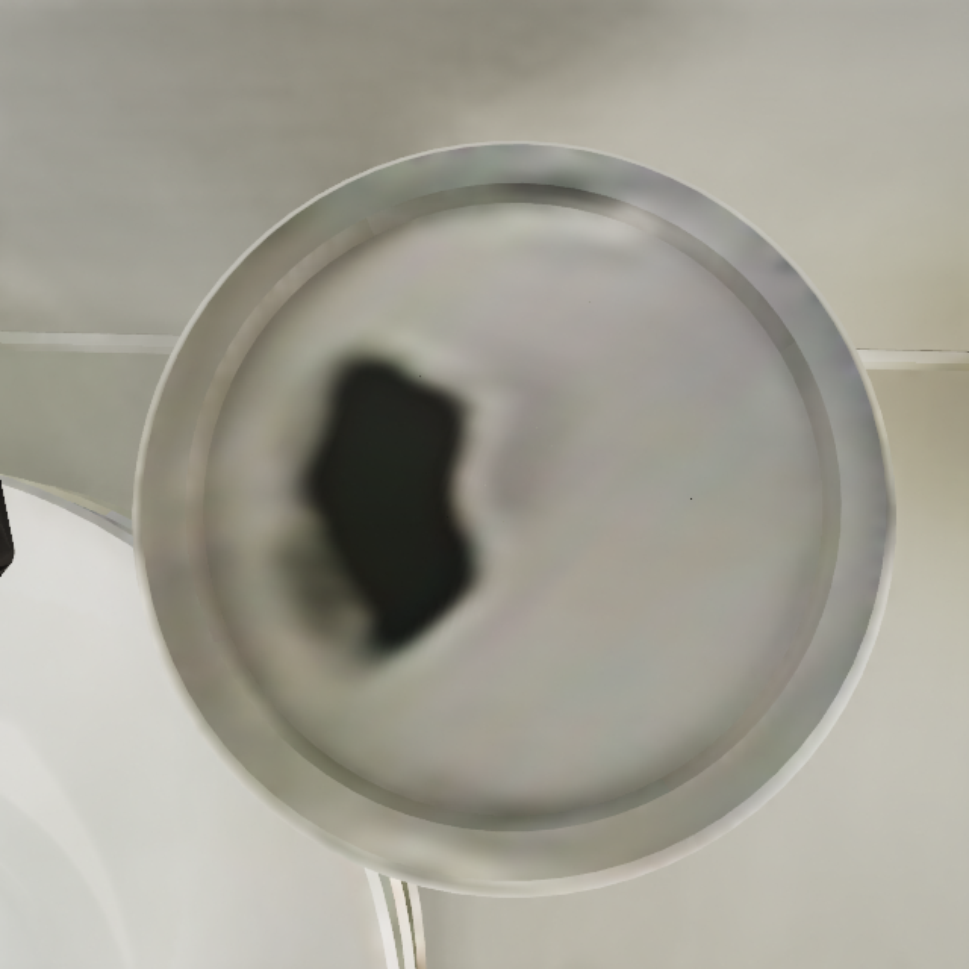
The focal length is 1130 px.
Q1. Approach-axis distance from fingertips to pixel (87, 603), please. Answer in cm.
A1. ~4.8 cm

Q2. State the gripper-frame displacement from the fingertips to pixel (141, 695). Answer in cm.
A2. Left: 5.1 cm, down: 5.8 cm, forward: 4.3 cm

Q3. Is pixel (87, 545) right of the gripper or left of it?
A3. Left

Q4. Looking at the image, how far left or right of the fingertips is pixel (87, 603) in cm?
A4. Left: 5.8 cm

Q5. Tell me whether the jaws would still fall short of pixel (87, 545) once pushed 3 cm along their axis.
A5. Yes

